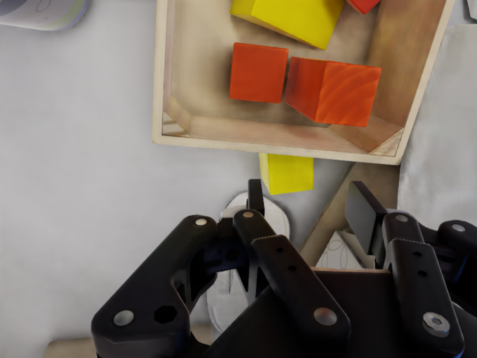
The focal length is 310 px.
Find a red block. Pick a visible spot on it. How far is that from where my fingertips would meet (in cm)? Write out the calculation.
Where the fingertips would meet: at (302, 192), depth ≈ 17.2 cm
Red block: at (312, 79), depth ≈ 16.0 cm
Ahead = object depth - fingertip depth = 16.0 - 17.2 = -1.2 cm
Right of the fingertips ≈ 0.3 cm
Down from the fingertips ≈ -5.9 cm
Straight-line distance = √(ahead² + right² + down²) = √((-1.2)² + 0.3² + (-5.9)²) = 6.0 cm
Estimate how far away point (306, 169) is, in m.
0.20
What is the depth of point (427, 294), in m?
0.08
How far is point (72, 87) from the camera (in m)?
0.19
